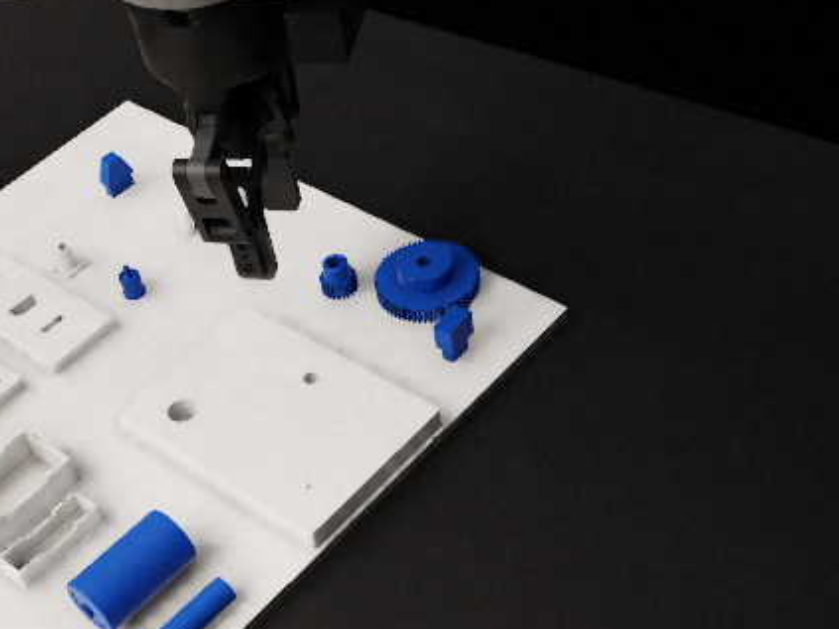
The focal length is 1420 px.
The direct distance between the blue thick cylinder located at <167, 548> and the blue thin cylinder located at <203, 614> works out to four centimetres.
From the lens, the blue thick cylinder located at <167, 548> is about seventy-one centimetres away.
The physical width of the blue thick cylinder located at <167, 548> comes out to three centimetres.
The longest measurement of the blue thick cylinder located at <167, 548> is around six centimetres.
